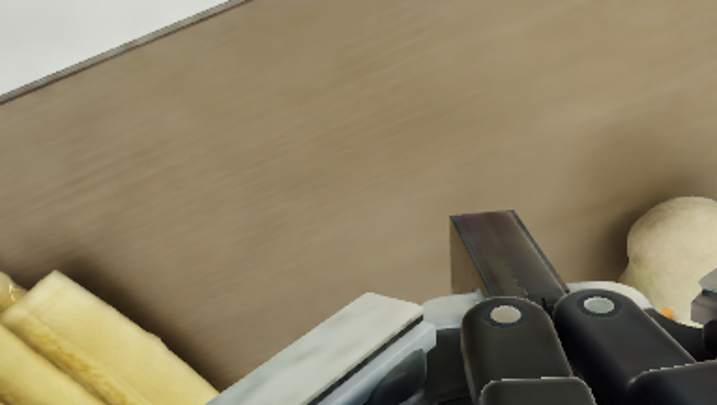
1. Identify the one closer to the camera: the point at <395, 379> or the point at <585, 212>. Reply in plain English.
Looking at the point at <395, 379> and the point at <585, 212>, what sits nearer the lens is the point at <395, 379>.
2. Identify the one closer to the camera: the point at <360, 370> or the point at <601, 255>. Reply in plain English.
Looking at the point at <360, 370> and the point at <601, 255>, what sits nearer the lens is the point at <360, 370>.
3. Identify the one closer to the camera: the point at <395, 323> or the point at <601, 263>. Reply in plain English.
Looking at the point at <395, 323> and the point at <601, 263>, what sits nearer the lens is the point at <395, 323>.
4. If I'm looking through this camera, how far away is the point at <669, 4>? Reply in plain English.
The point at <669, 4> sits 0.222 m from the camera.
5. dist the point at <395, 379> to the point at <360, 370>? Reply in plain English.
Going straight from the point at <395, 379> to the point at <360, 370> covers 0.005 m.
